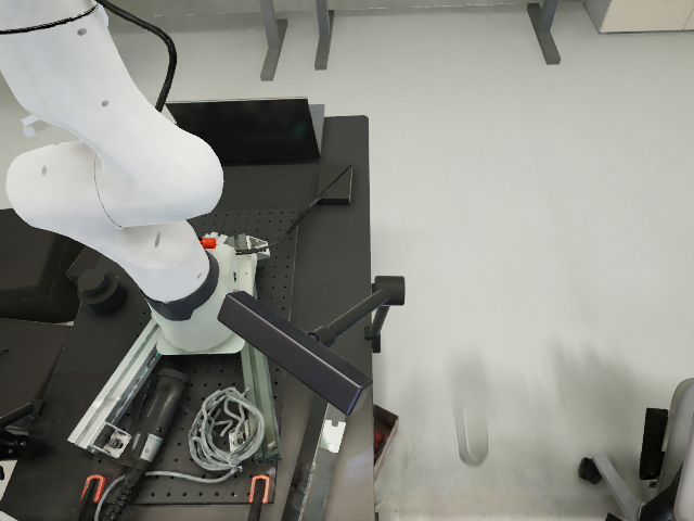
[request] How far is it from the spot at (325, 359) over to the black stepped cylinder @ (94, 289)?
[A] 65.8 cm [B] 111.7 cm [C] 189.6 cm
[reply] A
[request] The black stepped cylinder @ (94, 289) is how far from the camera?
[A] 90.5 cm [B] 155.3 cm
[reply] A
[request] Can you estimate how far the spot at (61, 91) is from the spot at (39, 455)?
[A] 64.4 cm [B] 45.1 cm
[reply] A
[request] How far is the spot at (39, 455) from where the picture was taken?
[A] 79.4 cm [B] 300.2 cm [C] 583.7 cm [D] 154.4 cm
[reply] A
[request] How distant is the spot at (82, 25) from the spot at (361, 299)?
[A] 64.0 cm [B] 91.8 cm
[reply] A
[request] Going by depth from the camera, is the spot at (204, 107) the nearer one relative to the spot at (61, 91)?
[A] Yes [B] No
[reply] B
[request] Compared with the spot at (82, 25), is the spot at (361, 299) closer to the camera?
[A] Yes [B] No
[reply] B
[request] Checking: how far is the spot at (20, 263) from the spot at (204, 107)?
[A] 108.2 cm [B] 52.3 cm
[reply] A
